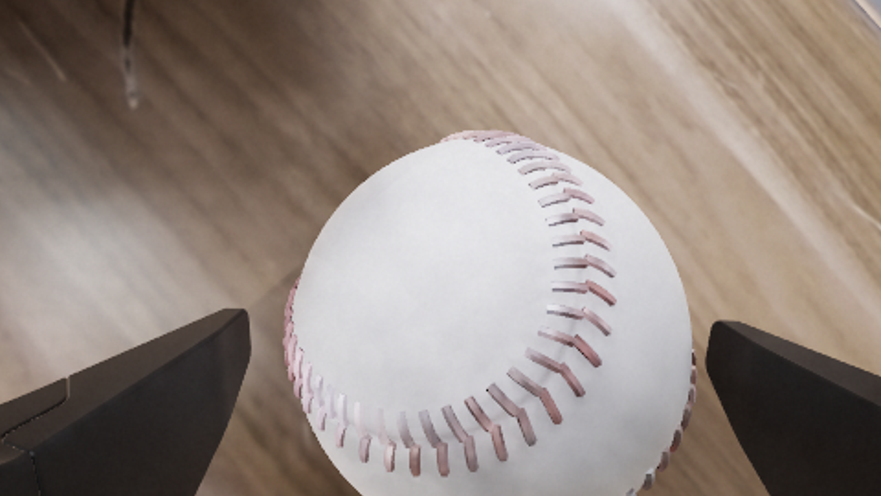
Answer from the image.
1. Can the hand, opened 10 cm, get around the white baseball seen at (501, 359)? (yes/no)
Yes
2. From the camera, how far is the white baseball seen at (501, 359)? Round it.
7 cm
